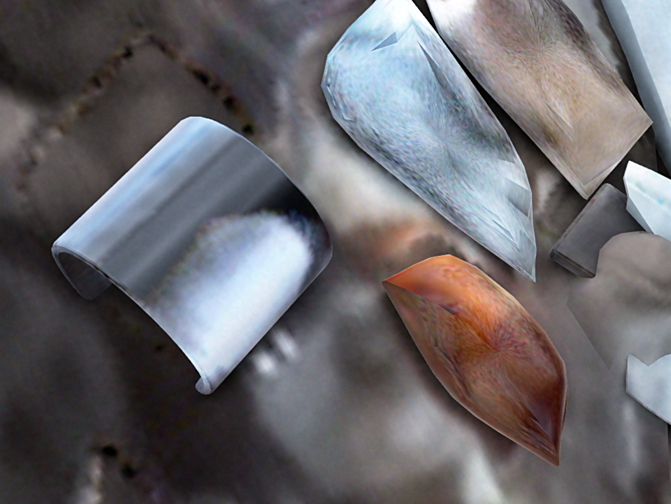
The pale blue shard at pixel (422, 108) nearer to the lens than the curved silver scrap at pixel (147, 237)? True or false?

False

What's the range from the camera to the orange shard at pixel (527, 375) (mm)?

245 mm

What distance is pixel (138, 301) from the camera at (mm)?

214 mm

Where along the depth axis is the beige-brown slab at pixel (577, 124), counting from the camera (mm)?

283 mm

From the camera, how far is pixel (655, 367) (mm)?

276 mm

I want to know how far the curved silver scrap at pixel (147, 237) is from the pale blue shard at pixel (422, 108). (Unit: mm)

94 mm

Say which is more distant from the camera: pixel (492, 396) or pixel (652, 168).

Pixel (652, 168)

